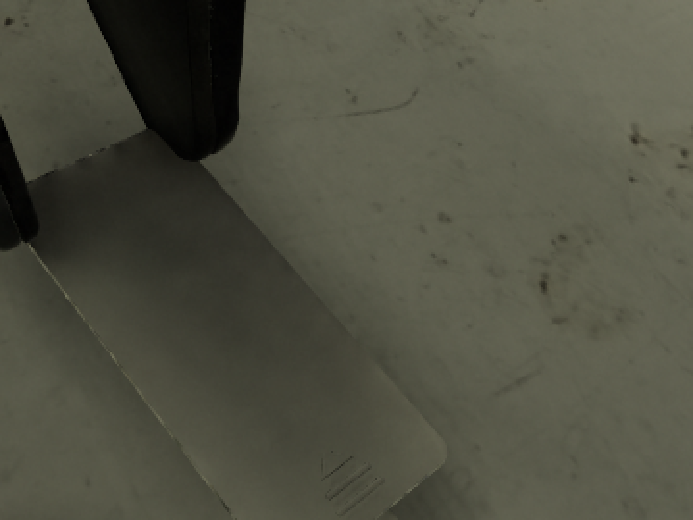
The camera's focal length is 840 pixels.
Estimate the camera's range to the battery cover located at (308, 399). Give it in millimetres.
About 99 mm

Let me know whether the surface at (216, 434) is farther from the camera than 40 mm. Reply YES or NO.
YES

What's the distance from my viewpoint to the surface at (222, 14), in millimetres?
About 96 mm

